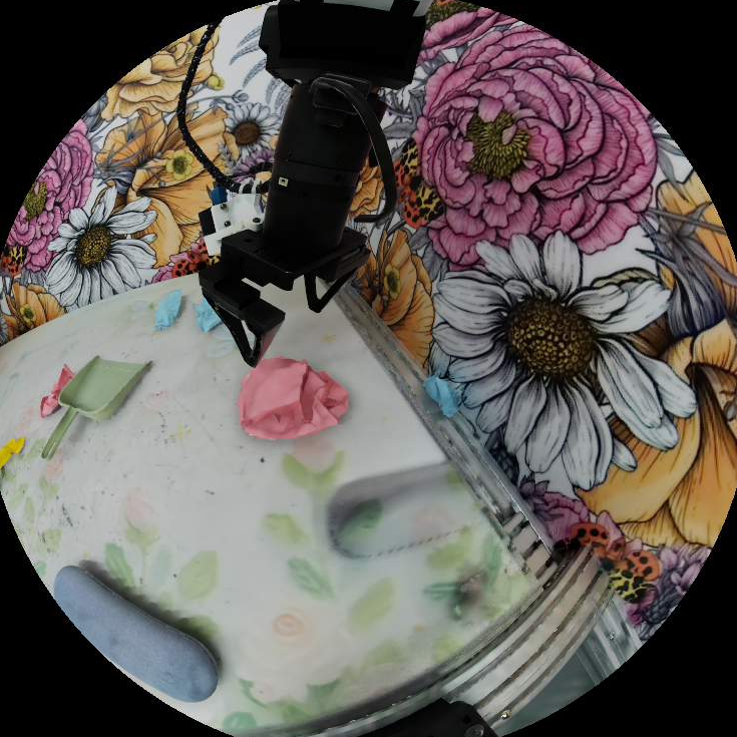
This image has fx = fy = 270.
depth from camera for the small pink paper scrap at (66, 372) 0.201 m
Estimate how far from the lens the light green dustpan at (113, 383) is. 0.235 m
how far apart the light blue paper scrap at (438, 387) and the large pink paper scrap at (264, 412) 0.226 m
